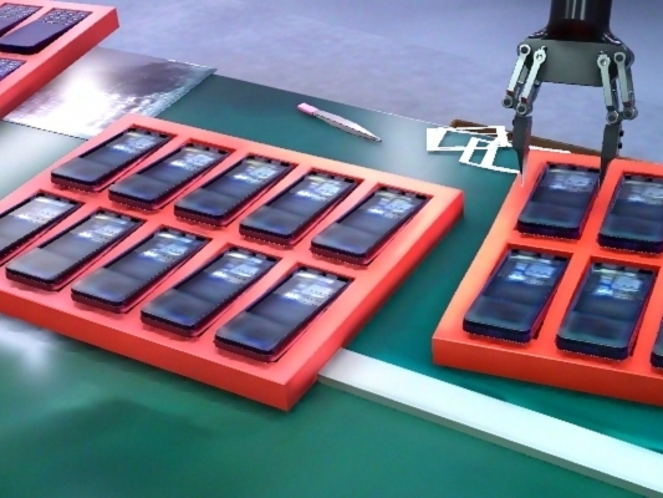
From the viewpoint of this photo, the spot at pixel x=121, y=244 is 108.9 centimetres away.
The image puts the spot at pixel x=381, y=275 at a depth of 102.1 centimetres.
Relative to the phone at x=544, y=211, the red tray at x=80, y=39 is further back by 40.8 centimetres.
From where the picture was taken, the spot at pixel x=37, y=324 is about 104.2 centimetres away.
